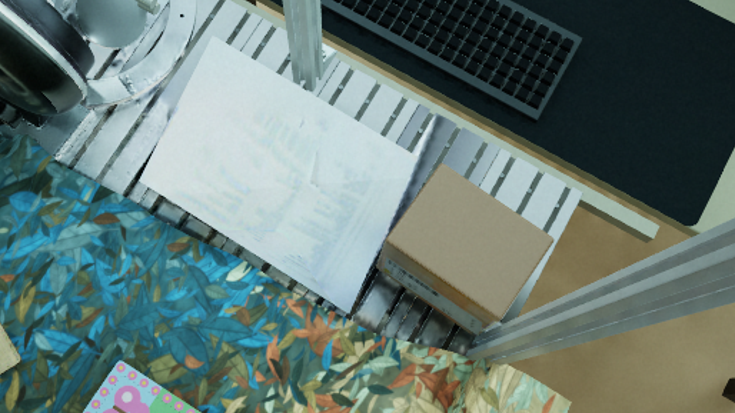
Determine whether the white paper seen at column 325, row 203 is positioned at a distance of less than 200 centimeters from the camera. Yes
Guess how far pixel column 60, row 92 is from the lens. It's 93.3 centimeters away.
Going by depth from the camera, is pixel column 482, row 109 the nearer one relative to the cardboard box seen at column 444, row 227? No
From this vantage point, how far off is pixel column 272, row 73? I'd say 105.7 centimeters.
